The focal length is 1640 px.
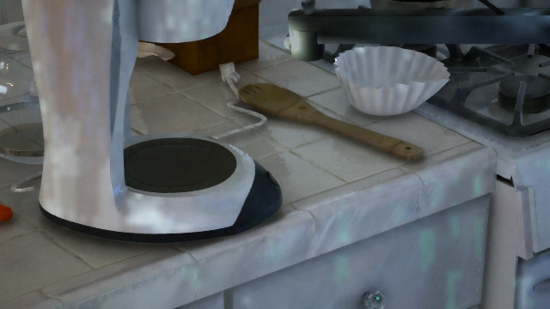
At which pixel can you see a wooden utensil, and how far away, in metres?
[267,98], 2.054 metres

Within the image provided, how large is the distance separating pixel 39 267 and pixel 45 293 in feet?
0.177

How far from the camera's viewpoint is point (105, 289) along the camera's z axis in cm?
163.1

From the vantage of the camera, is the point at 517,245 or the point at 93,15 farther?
the point at 517,245

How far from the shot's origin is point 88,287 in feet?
5.337

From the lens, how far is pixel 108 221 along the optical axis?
5.578 ft

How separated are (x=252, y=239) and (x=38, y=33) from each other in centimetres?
31.2

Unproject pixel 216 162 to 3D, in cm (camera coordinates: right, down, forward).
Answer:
(-6.4, 0.9, 178.0)

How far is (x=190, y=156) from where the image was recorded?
1795 mm

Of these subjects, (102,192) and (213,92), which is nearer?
(102,192)

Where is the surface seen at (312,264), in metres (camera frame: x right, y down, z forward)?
(0.041, 0.122, 1.812)

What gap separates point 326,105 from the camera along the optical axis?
2054 mm

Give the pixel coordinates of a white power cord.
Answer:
[225, 68]

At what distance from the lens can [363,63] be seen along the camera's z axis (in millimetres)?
2093

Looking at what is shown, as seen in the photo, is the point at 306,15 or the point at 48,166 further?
the point at 48,166

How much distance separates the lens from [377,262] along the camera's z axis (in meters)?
1.873

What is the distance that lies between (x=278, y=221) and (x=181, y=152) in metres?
0.139

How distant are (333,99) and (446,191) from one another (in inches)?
9.66

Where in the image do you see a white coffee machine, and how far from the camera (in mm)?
[133, 200], 1698 mm

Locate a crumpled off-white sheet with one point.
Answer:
[151,49]

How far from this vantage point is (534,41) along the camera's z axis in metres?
1.203

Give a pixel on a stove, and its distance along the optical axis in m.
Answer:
(460, 93), 2.049 m
